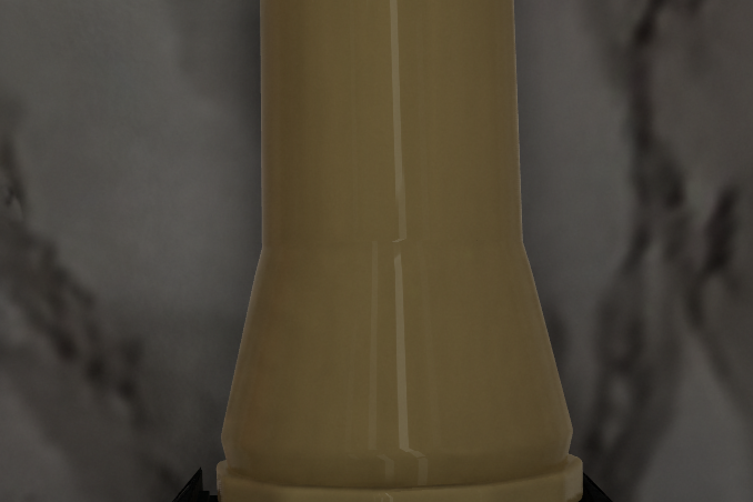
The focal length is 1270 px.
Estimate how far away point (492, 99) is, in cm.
16.2
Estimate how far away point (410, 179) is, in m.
0.157
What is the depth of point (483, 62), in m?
0.161
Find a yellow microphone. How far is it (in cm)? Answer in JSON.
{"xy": [374, 501], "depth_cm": 15.3}
